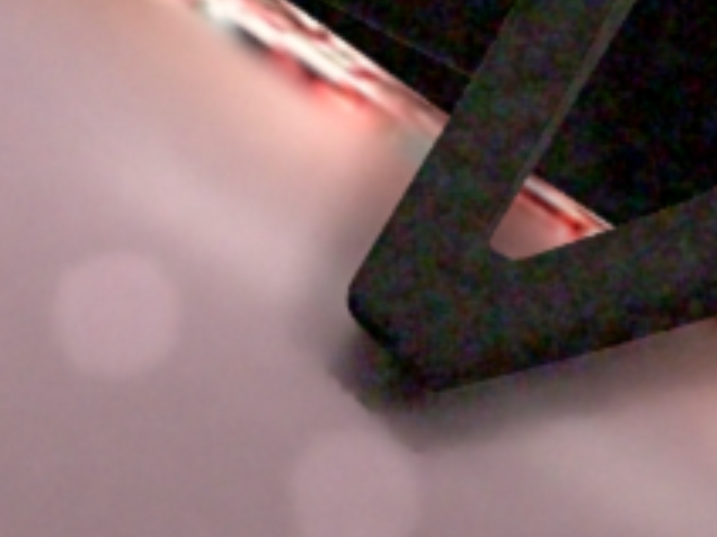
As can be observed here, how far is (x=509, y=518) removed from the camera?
24.1 centimetres

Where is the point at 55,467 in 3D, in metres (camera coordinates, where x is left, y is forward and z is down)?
(0.031, 0.244, 0.021)

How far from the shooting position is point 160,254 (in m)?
0.26

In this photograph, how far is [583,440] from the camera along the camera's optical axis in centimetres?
24.6

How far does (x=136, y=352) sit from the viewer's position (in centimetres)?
25.2

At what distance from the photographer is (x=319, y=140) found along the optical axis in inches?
10.52

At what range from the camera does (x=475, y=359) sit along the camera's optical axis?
24.2 cm

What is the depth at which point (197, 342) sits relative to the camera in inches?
9.95

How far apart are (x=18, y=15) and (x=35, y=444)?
5.9 centimetres

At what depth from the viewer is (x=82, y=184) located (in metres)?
0.26

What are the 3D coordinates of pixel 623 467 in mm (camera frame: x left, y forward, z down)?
(-27, 244, 21)

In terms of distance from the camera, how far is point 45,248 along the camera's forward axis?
0.26 meters

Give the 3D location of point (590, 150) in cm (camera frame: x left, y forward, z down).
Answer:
(-3.2, 32.5, -1.6)
